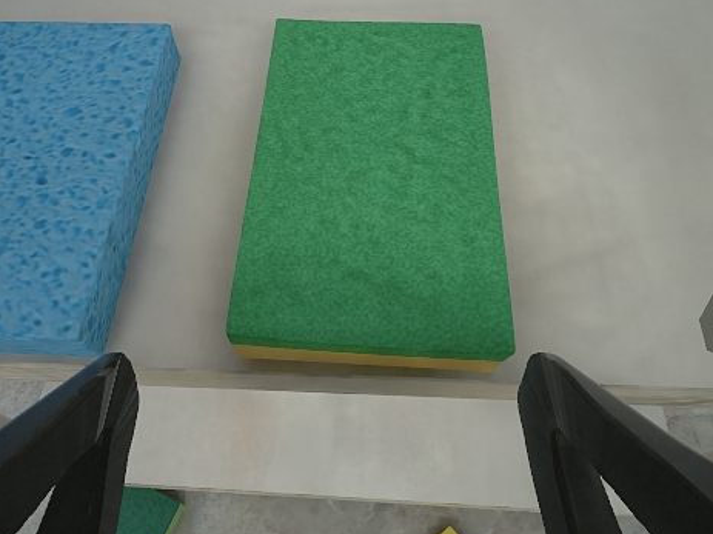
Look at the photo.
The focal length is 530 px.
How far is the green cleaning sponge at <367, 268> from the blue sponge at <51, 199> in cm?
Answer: 9.3 cm
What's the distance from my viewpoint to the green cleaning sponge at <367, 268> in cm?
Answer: 13.2 cm
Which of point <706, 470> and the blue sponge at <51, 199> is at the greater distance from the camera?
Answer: The blue sponge at <51, 199>
